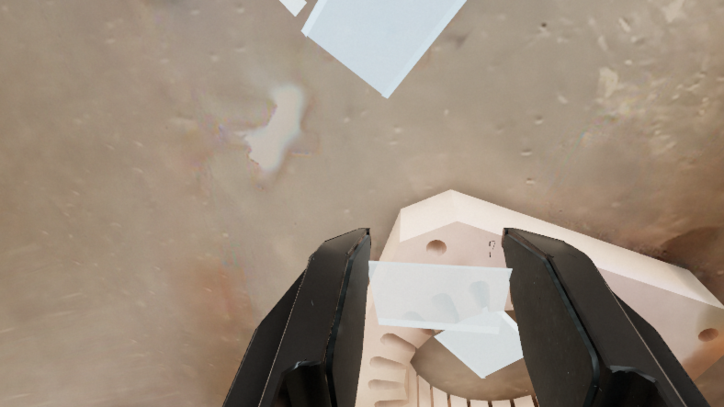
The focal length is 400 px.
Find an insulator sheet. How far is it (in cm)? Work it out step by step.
Position in the image: (450, 285)
Edge pixels: (373, 294), (506, 301)
Apparent span = √((506 - 373)² + (301 - 294)²) = 133 px
Real span ≈ 3.6 cm
Depth = focal length · real span / apparent span = 400 · 3.6 / 133 = 10.8 cm
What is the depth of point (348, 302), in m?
0.071
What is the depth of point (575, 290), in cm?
6.6
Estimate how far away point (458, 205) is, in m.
0.134
